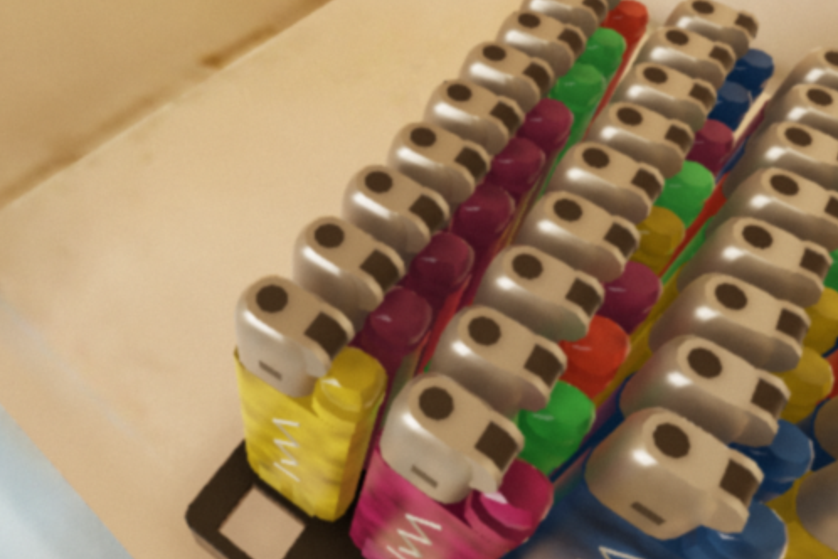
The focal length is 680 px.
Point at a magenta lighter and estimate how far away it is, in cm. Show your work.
Location: (421, 490)
Endpoints: (375, 441), (514, 548)
Apparent span = sqrt((514 - 375)^2 + (548 - 441)^2) = 175 px
True span ≈ 2.3 cm
Distance from the camera = focal length * true span / apparent span = 680 * 2.3 / 175 = 8.9 cm
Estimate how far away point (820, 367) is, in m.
0.098
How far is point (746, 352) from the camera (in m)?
0.097
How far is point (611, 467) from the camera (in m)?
0.089
